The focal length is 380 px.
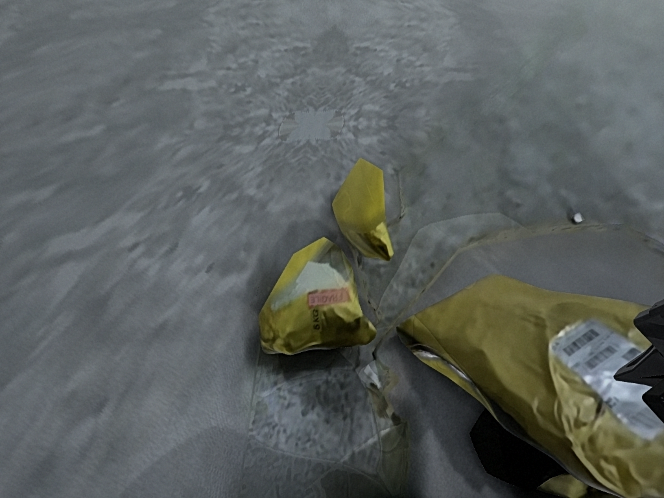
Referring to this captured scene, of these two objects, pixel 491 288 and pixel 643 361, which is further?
pixel 491 288

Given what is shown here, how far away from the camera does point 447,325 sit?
0.63 metres

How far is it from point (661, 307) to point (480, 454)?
388 millimetres

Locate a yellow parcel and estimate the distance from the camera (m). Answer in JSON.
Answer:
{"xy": [329, 314], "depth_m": 0.635}

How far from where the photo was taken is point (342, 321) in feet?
2.08

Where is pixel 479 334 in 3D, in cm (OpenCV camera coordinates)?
(23.1, 13.4, 59.3)

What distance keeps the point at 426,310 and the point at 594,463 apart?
0.31 metres

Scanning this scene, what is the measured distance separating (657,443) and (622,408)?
1.90 inches

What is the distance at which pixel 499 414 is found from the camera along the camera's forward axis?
537 millimetres

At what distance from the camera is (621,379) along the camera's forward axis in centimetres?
36.0

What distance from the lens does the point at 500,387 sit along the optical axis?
20.74 inches

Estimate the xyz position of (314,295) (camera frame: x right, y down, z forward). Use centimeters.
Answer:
(-3.1, 8.0, 65.0)

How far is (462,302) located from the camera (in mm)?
653

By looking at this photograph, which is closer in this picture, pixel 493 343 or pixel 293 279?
pixel 493 343

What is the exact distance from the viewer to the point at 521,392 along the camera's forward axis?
0.51 meters

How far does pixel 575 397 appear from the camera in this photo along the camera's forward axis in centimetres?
49.1

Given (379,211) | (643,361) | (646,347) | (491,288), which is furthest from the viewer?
(379,211)

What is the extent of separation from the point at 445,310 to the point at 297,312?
0.26 metres
